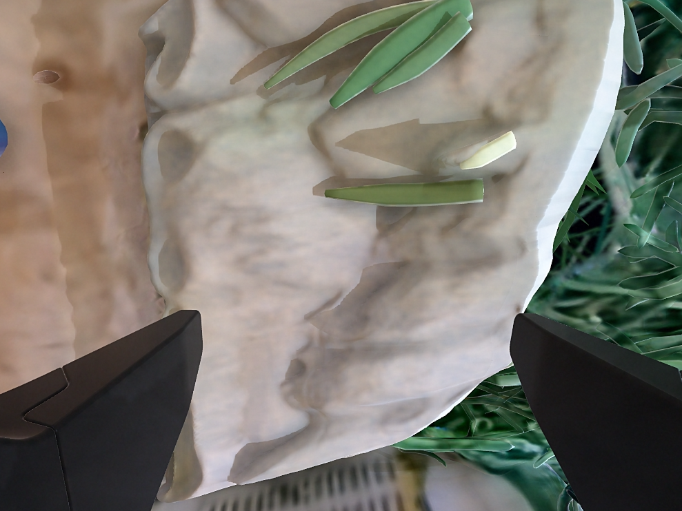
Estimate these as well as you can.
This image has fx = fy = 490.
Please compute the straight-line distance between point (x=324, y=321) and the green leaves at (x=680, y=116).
Approximately 24.4 cm.
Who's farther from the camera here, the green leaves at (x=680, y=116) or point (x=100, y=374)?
The green leaves at (x=680, y=116).
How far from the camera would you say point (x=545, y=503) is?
Approximately 37.0 cm.
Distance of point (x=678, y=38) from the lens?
Approximately 27.0 cm.
